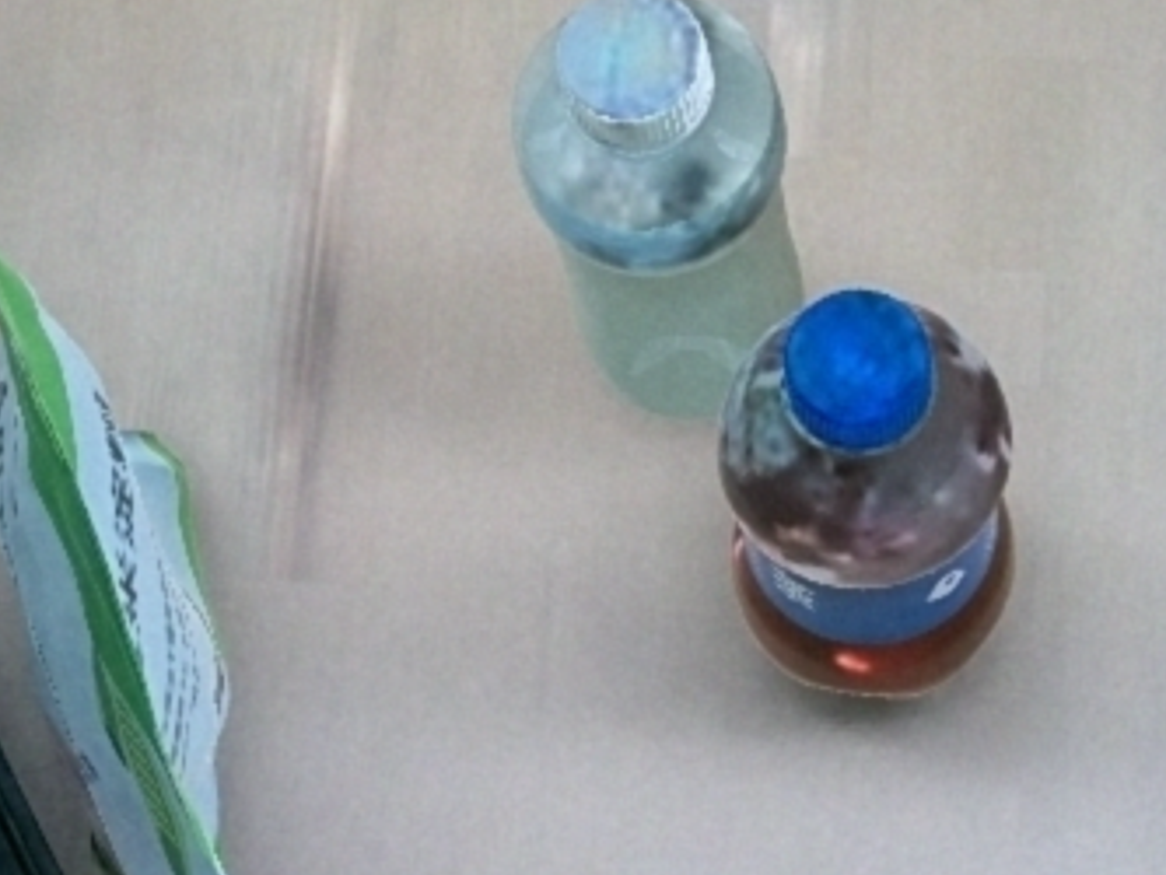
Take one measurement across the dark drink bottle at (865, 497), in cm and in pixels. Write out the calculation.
True size ≈ 5.8 cm
Opposite edges: (729, 502), (1004, 493)
Size in pixels = sqrt((1004 - 729)^2 + (502 - 493)^2) = 275 px
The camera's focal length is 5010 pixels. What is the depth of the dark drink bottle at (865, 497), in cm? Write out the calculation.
Distance = focal length * true size / size in pixels = 5010 * 5.8 / 275 = 105.7 cm
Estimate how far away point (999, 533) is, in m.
1.116
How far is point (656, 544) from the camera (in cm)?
117.1
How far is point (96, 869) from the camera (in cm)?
115.5
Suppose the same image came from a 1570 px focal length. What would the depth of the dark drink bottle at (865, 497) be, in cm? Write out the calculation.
Distance = focal length * true size / size in pixels = 1570 * 5.8 / 275 = 33.1 cm
